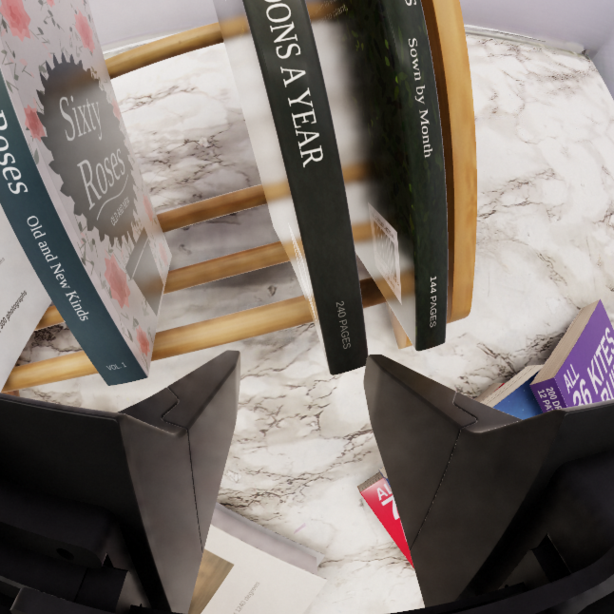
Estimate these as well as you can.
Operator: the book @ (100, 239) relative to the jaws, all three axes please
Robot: 8.5 cm left / 3.1 cm up / 5.5 cm forward
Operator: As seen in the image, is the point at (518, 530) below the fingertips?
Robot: yes
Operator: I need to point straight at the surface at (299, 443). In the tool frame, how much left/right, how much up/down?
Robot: 1.1 cm right / 12.9 cm down
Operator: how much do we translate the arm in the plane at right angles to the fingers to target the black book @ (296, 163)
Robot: 0.3 cm left / 5.9 cm up
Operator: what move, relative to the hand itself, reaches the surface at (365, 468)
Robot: 6.0 cm right / 14.5 cm down / 10.7 cm forward
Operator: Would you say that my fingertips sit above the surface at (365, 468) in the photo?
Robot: yes
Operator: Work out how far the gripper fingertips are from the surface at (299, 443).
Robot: 17.7 cm
